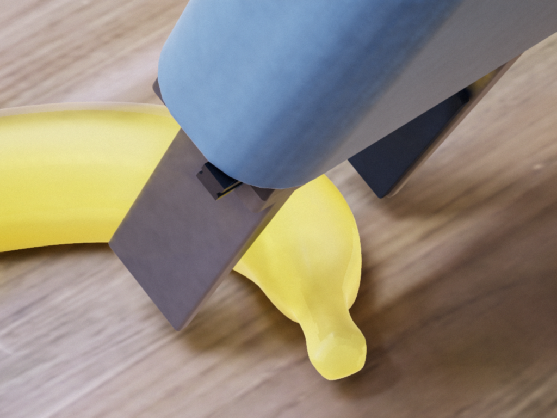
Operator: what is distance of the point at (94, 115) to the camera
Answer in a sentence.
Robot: It's roughly 0.604m from the lens.
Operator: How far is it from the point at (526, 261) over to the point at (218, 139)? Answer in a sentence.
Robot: They're about 0.167m apart.
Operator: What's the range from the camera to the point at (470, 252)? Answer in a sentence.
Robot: It's 0.610m away.
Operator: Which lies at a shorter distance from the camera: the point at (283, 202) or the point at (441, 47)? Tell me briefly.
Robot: Going with the point at (441, 47).
